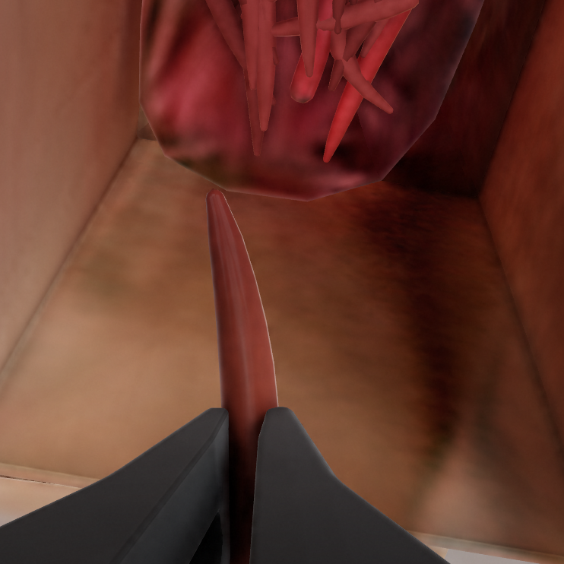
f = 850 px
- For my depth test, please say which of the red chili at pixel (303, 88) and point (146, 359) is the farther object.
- the red chili at pixel (303, 88)
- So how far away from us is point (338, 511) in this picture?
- 6.7 cm
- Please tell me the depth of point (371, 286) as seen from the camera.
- 32.7 cm
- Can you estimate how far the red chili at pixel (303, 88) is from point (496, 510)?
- 16.7 cm
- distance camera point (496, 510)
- 23.1 cm
